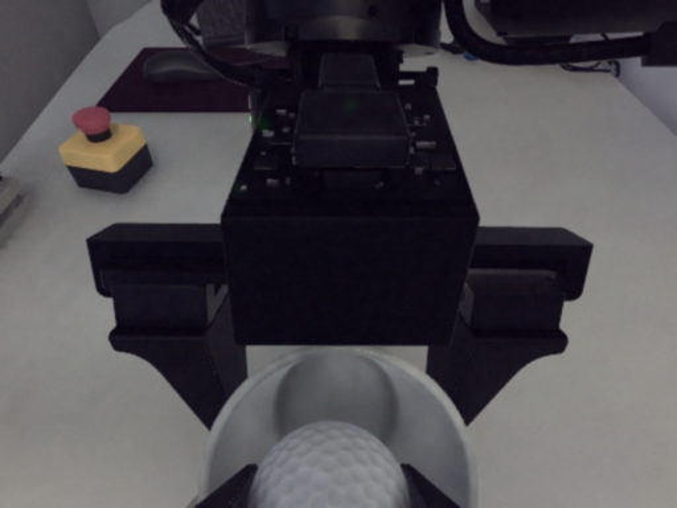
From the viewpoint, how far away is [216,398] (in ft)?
0.49

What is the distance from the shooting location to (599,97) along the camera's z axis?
0.72m

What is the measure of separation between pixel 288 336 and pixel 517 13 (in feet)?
0.28

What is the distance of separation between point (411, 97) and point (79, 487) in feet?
1.14

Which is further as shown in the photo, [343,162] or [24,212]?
[24,212]

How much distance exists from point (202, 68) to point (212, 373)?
0.71 metres

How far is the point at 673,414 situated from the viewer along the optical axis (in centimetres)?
34.1

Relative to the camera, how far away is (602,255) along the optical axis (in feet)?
1.52

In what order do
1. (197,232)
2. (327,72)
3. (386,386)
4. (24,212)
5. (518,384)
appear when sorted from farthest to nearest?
(24,212), (518,384), (386,386), (197,232), (327,72)

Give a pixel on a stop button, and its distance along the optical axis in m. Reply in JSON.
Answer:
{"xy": [101, 147], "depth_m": 0.494}

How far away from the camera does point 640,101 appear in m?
0.74

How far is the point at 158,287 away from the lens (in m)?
0.13

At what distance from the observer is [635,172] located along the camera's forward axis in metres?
0.57

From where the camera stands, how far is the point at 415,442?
176 millimetres

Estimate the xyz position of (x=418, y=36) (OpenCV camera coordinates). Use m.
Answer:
(0.020, -0.055, 0.107)

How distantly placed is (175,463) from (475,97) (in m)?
0.68

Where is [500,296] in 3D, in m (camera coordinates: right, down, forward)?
(0.051, 0.014, 0.134)

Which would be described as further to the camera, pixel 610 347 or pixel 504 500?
pixel 610 347
